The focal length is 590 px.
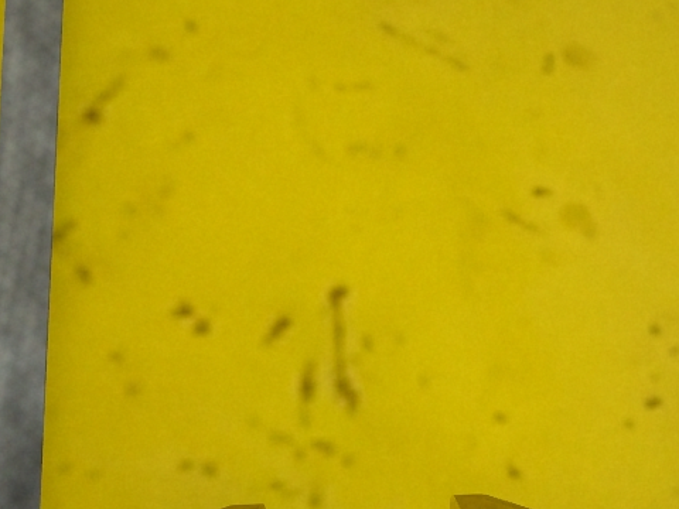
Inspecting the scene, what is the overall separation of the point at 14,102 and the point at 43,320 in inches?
2.00

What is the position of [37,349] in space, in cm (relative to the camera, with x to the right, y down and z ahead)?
(-6.7, 2.1, 13.6)

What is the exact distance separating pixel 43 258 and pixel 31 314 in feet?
0.042

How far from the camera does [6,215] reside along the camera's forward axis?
0.457ft

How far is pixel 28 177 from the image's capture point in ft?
0.460

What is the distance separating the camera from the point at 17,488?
132mm

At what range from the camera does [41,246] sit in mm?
138

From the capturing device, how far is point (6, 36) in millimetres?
144

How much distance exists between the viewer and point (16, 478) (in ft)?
0.433

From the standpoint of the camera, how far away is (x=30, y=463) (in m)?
0.133

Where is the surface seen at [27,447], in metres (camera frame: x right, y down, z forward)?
(-0.068, 0.043, 0.133)

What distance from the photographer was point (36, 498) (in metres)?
0.132

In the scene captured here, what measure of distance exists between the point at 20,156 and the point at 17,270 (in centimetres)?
2.6
